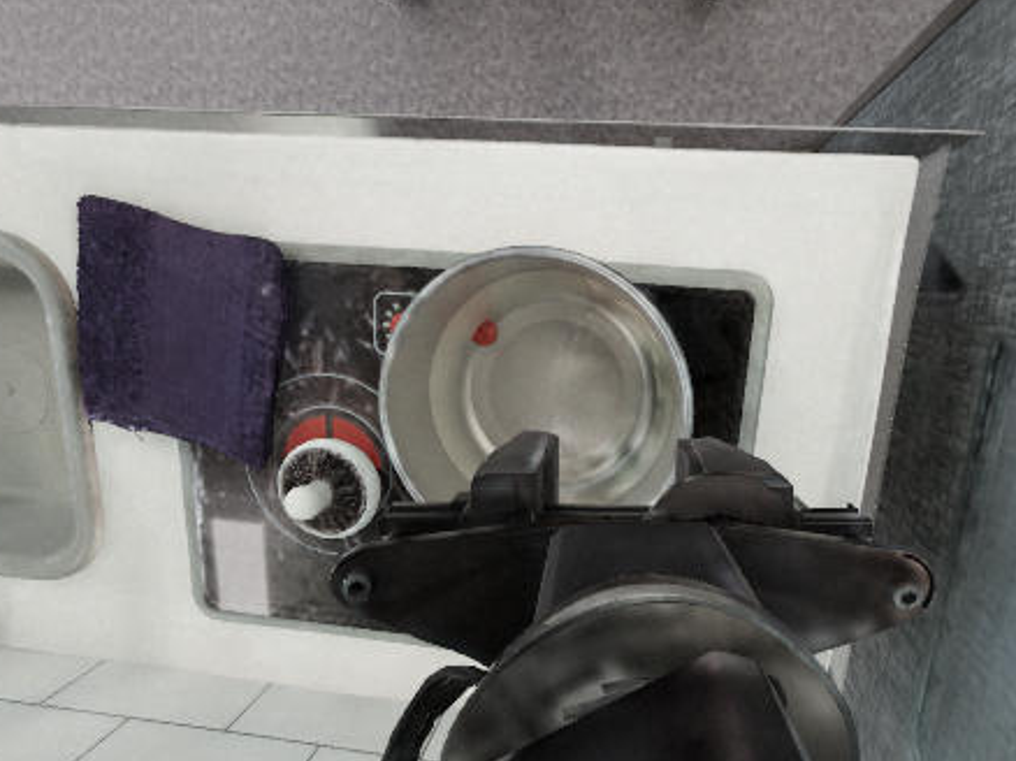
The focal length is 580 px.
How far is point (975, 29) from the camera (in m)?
0.35
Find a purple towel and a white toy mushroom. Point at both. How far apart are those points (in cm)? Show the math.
Purple towel: pixel (209, 332), depth ≈ 26.2 cm
White toy mushroom: pixel (332, 493), depth ≈ 25.5 cm
Difference in the image plane ≈ 9.3 cm
Depth difference = 26.2 - 25.5 = 0.7 cm
Total distance = sqrt(difference in the image plane^2 + depth difference^2) = sqrt(9.3^2 + 0.7^2) = 9.3 cm
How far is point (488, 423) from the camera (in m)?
0.26
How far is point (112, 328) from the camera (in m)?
0.27
